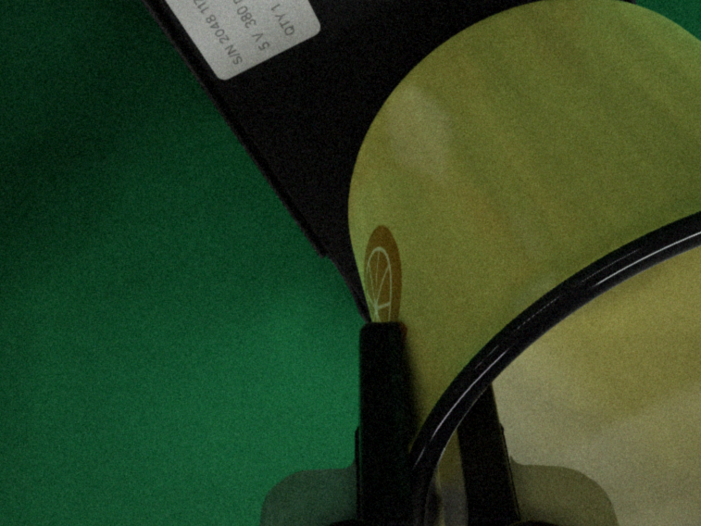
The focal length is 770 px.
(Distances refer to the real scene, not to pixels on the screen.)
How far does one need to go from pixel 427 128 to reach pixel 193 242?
0.177 m

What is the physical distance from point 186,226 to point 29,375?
0.100 meters

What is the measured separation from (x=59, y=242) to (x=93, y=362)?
0.206ft

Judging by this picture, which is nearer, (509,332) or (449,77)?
(509,332)

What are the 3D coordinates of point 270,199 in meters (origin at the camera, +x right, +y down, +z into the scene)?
(-0.030, -0.024, 0.288)

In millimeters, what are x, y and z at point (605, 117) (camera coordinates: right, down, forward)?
(36, -21, 110)

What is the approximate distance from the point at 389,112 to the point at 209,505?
301 mm

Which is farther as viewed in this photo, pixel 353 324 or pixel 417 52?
pixel 353 324

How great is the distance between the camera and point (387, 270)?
0.429ft

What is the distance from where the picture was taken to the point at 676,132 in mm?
103

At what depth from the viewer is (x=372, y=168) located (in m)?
0.147

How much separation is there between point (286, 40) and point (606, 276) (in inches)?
4.35

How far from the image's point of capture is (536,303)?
8.8 cm

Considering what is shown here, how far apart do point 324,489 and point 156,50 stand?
18.6 centimetres

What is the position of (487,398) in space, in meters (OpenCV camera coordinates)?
(0.019, 0.019, 0.107)

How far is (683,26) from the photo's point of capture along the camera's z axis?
0.893 ft

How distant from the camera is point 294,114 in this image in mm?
185

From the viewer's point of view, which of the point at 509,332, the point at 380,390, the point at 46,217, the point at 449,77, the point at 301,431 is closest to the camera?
the point at 509,332

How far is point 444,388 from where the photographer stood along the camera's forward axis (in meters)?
0.101

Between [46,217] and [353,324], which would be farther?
[353,324]

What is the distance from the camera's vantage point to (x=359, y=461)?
0.103 metres

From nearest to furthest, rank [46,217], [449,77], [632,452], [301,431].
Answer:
[449,77]
[632,452]
[46,217]
[301,431]

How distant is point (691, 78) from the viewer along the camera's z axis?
116mm
